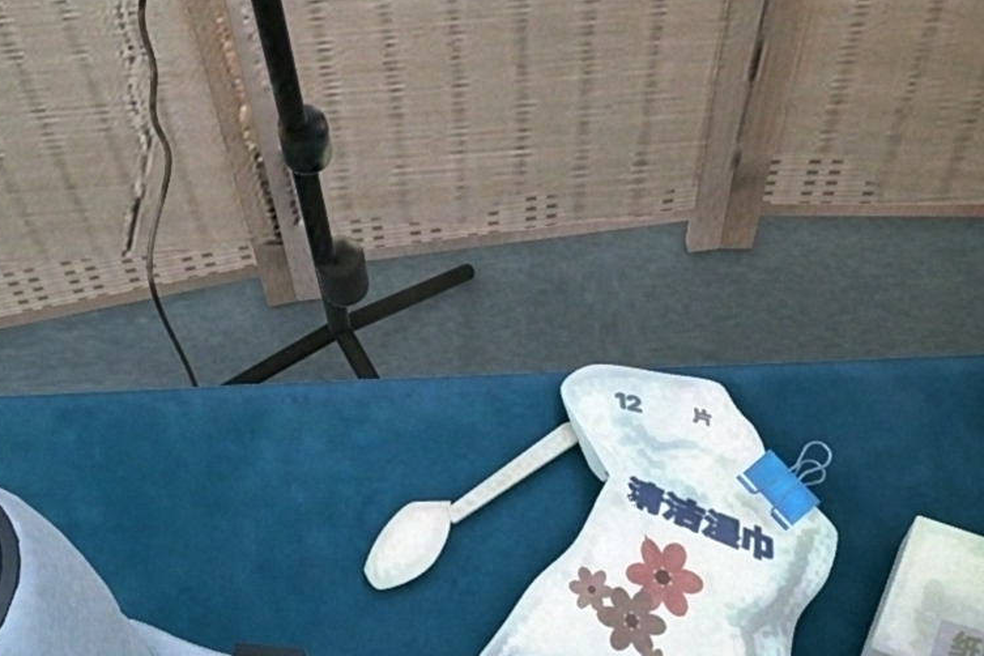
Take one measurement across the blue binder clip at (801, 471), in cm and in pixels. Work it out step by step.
True size: about 3.8 cm
Opposite edges: (767, 500), (829, 448)
Size in the image = sqrt((829 - 767)^2 + (500 - 448)^2) = 81 px
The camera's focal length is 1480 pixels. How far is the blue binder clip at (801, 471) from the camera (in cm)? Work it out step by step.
Distance = focal length * true size / size in the image = 1480 * 3.8 / 81 = 69.4 cm
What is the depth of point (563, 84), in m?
1.398
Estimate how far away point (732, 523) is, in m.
0.683
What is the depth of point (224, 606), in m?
0.727
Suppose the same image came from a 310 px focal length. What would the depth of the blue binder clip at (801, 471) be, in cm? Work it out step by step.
Distance = focal length * true size / size in the image = 310 * 3.8 / 81 = 14.5 cm
